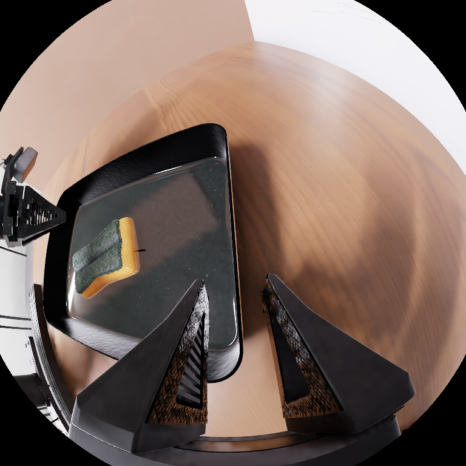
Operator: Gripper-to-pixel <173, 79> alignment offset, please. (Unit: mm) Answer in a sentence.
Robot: Centering the claw on pixel <173, 79> means moving it 123 mm to the left and 216 mm up.
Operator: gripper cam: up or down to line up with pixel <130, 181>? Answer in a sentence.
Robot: From the wrist cam's viewpoint, getting the tool on pixel <130, 181> means going up.
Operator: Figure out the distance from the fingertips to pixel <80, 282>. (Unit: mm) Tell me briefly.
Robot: The distance separating pixel <80, 282> from the fingertips is 177 mm.
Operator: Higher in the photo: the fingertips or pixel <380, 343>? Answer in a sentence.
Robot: In the photo, the fingertips appear higher than pixel <380, 343>.
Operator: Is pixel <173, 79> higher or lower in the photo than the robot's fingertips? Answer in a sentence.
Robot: In the photo, pixel <173, 79> appears higher than the robot's fingertips.
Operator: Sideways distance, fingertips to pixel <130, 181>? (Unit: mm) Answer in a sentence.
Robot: The off-center distance of pixel <130, 181> from the gripper centerline is 116 mm to the left.
